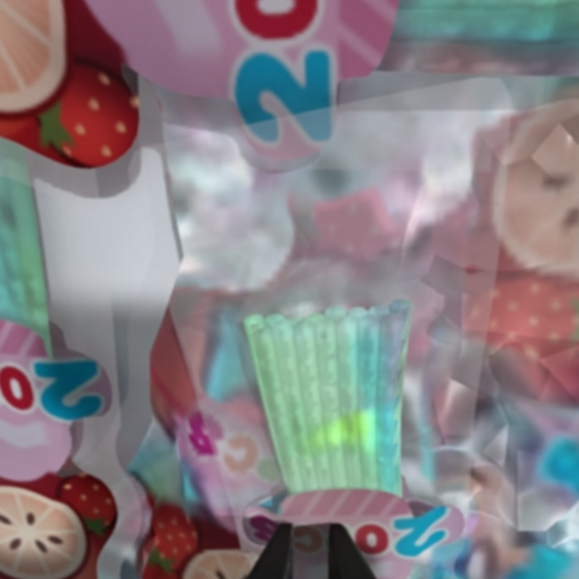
### Pick the nearer of the clear candy packet seen at <282, 331> and point <76, 480>.
The clear candy packet seen at <282, 331>

### Depth of point <230, 51> from the viewer?
Approximately 75mm

### Point <128, 574> and point <83, 150>: which one is nearer to the camera?
Point <83, 150>

